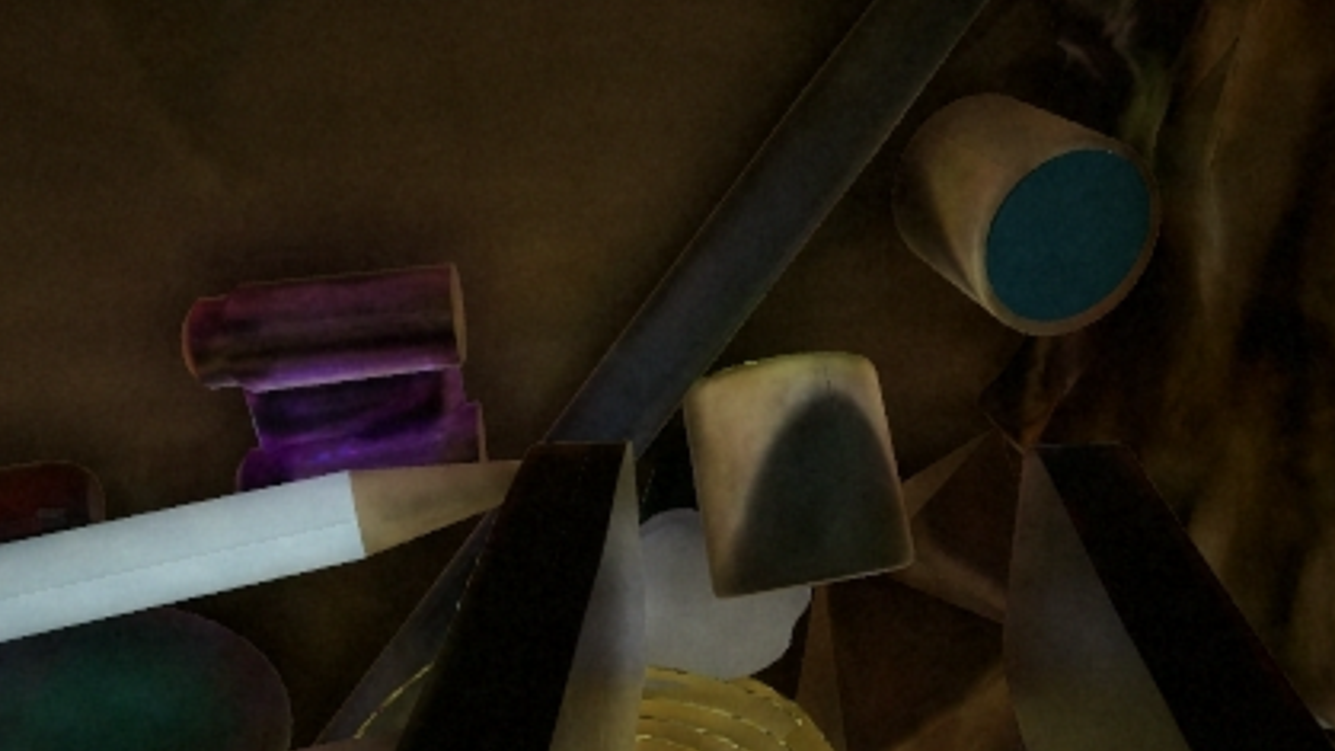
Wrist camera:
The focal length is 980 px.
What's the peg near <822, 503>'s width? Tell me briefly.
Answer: roughly 1.8 cm
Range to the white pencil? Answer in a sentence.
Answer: The white pencil sits about 7.9 cm away.
